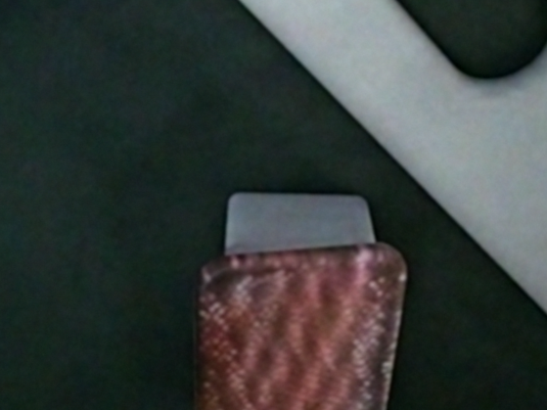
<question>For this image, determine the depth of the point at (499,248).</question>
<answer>about 18.1 cm</answer>
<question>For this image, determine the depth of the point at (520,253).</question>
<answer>about 18.1 cm</answer>
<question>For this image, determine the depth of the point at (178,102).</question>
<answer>about 17.1 cm</answer>
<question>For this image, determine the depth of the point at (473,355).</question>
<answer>about 20.8 cm</answer>
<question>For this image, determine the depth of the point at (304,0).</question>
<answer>about 15.2 cm</answer>
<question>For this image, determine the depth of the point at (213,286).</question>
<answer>about 15.1 cm</answer>
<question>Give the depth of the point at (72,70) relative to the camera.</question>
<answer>about 16.8 cm</answer>
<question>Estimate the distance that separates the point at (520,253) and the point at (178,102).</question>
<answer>about 8.3 cm</answer>
